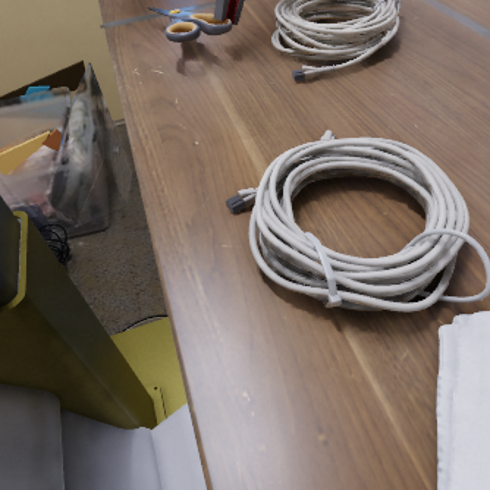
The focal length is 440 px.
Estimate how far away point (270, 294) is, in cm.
31.3
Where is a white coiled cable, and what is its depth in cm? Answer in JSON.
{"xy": [333, 41], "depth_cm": 52.0}
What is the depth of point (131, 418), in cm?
65.1
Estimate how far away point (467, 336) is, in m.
0.27
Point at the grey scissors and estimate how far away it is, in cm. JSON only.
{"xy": [184, 25], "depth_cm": 54.3}
